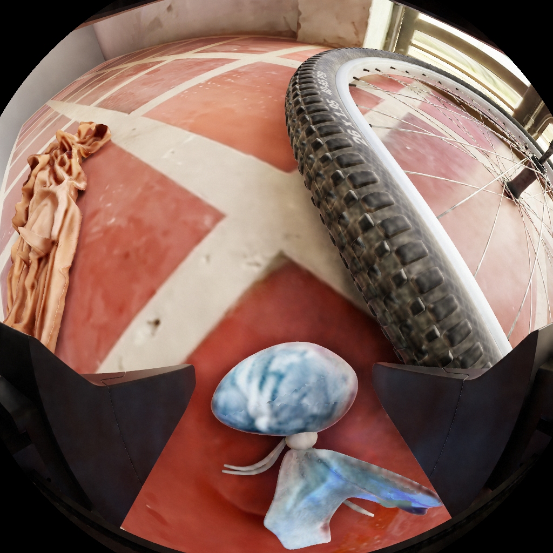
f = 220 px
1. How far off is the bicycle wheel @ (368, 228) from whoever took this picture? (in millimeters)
Around 84 mm.
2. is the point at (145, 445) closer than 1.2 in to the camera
nope
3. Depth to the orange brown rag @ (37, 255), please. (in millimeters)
About 105 mm.
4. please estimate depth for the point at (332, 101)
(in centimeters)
It's about 10.9 cm away.
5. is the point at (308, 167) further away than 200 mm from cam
nope
